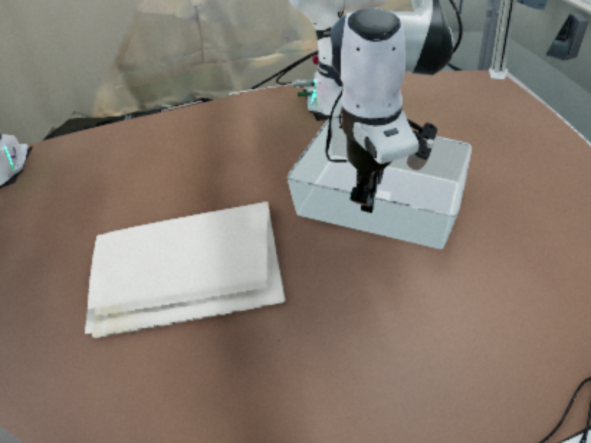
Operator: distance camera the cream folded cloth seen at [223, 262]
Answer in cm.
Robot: It's roughly 78.7cm from the lens.
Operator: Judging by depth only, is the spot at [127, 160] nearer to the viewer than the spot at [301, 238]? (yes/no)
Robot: no
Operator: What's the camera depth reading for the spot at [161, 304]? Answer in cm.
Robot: Roughly 73.6cm from the viewpoint.
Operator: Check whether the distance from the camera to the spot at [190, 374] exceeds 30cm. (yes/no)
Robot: yes
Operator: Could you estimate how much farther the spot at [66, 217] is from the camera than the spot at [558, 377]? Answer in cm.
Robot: 39.0cm, approximately.
